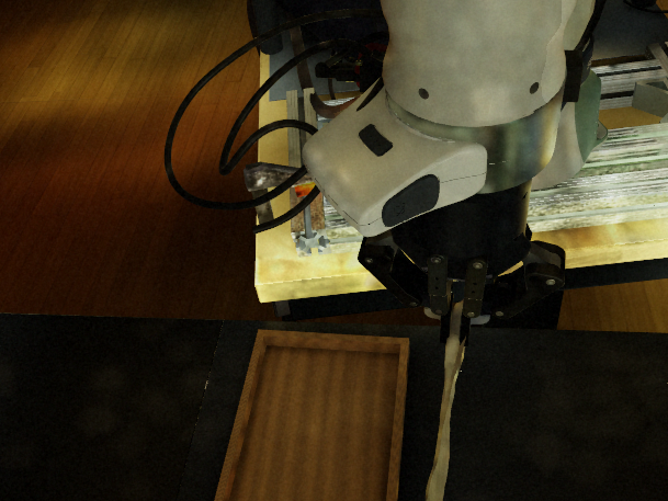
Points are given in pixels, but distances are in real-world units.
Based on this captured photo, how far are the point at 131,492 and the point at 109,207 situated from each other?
153.5cm

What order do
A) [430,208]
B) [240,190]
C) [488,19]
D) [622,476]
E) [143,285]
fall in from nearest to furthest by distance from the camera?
[488,19] < [430,208] < [622,476] < [143,285] < [240,190]

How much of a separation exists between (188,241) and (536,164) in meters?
1.688

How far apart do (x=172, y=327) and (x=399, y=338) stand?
0.853ft

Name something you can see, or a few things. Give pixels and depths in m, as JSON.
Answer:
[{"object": "wooden tray", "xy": [370, 342], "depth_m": 0.753}]

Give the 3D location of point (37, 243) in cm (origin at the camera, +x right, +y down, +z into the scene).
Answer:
(-83.5, -1.8, 203.1)

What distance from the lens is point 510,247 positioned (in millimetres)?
437

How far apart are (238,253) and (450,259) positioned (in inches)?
59.35

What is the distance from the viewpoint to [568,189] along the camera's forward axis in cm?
80.0

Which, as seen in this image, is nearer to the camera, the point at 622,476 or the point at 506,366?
the point at 622,476

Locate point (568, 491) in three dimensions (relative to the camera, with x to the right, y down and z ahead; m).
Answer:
(0.207, 0.213, 0.653)

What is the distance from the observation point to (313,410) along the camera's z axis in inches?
28.47

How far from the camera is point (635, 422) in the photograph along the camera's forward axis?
0.693 metres

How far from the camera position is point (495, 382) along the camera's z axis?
736mm

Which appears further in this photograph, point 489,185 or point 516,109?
point 489,185

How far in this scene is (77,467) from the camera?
71.2 centimetres

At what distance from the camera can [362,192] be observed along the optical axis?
34.6 centimetres

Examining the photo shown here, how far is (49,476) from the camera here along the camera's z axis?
70.8 cm
